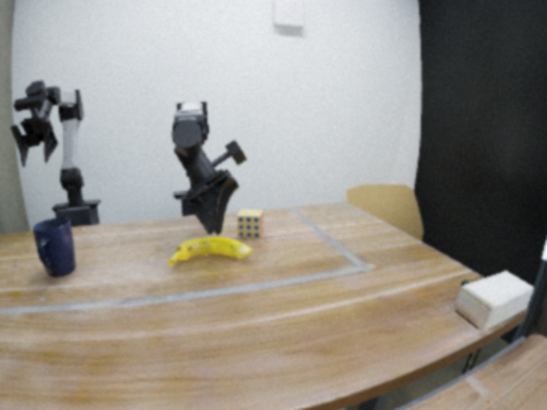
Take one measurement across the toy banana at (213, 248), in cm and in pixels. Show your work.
Actual size ≈ 14.5 cm
Edges: (175, 253), (246, 245)
Apparent size = sqrt((246 - 175)^2 + (253 - 245)^2) = 71 px
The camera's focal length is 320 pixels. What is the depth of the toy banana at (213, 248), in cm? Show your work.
Distance = focal length * actual size / apparent size = 320 * 14.5 / 71 = 65.4 cm
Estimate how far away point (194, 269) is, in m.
0.608
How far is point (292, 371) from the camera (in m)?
0.346
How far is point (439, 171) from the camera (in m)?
1.920
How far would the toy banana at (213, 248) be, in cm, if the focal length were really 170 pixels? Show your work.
Distance = focal length * actual size / apparent size = 170 * 14.5 / 71 = 34.7 cm
